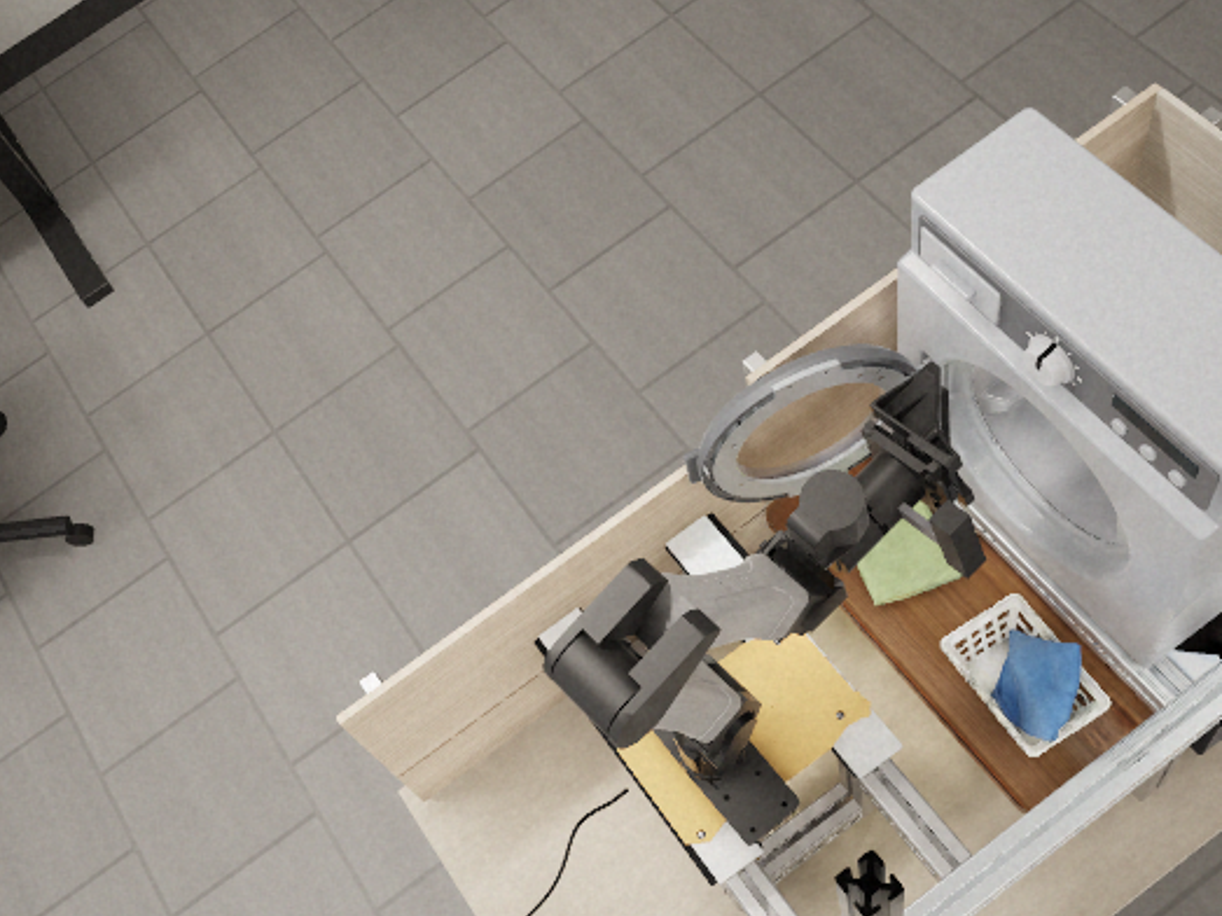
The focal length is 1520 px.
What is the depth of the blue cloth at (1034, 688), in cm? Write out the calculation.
True span ≈ 9.8 cm
Edge pixels: (1022, 731), (1049, 640)
Span in pixels = sqrt((1049 - 1022)^2 + (731 - 640)^2) = 95 px
Distance from the camera = focal length * true span / span in pixels = 1520 * 9.8 / 95 = 156.8 cm
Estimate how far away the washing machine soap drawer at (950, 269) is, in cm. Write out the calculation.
True span ≈ 10.0 cm
Edge pixels: (920, 242), (999, 311)
Span in pixels = sqrt((999 - 920)^2 + (311 - 242)^2) = 105 px
Distance from the camera = focal length * true span / span in pixels = 1520 * 10.0 / 105 = 144.8 cm
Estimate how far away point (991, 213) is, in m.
1.34
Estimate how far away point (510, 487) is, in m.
2.85
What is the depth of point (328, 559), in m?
2.87
